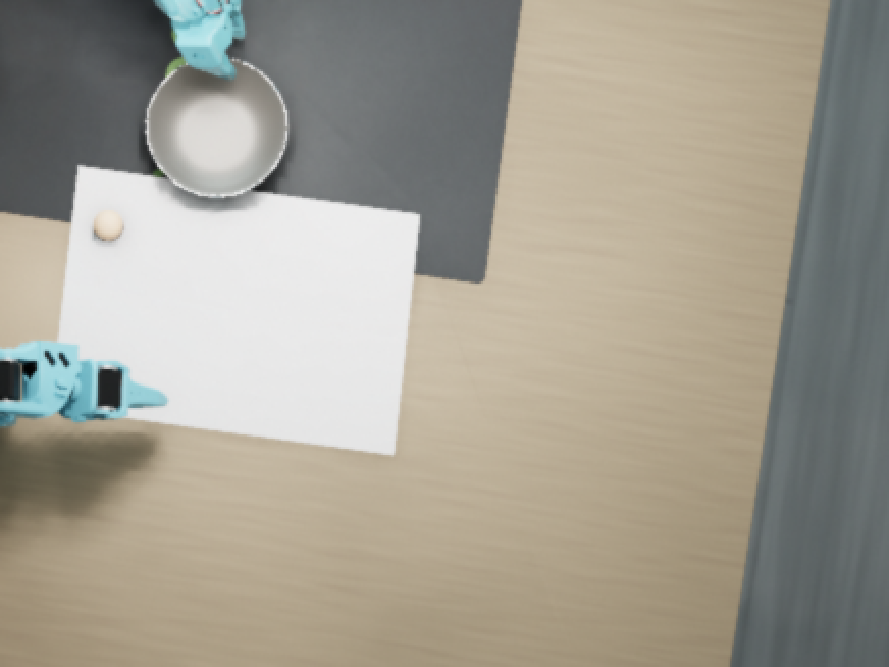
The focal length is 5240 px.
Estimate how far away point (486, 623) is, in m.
4.467
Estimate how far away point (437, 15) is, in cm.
454.2
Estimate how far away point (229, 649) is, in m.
4.455
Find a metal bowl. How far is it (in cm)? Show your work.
Location: (190, 147)
Edges: (147, 138), (287, 118)
Span in the image = sqrt((287 - 147)**2 + (138 - 118)**2) = 141 px
Real span ~ 12.1 cm
Depth = focal length * real span / span in the image = 5240 * 12.1 / 141 = 449.7 cm
